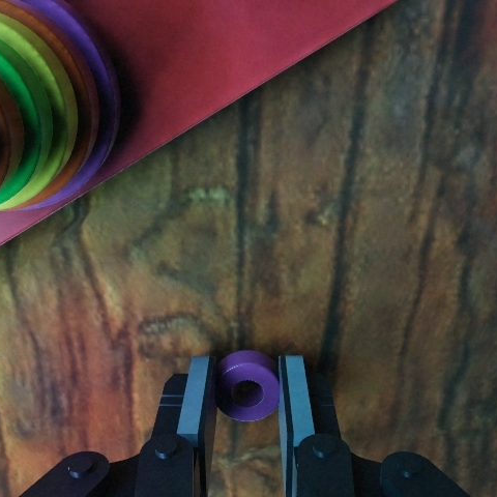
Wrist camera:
The width of the small purple ring near (267, 371) is two centimetres.
The small purple ring near (267, 371) has a depth from the camera of eighteen centimetres.
